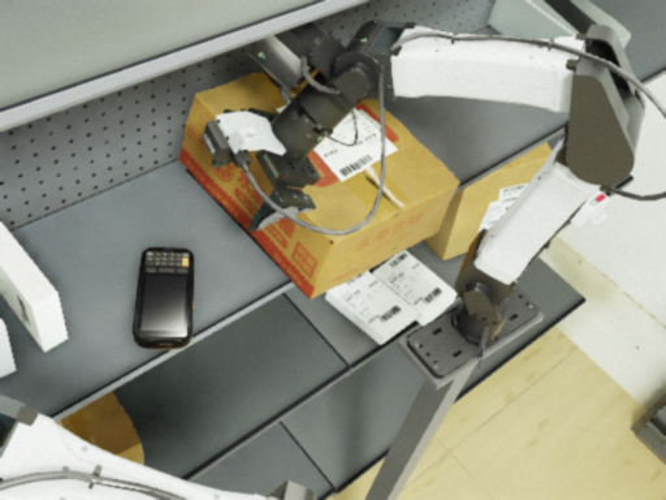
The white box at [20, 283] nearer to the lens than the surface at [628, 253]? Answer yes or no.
Yes

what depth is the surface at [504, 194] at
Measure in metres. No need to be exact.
About 1.62 meters

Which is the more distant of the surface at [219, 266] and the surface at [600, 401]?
The surface at [600, 401]

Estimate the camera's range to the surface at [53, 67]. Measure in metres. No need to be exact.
About 0.59 meters

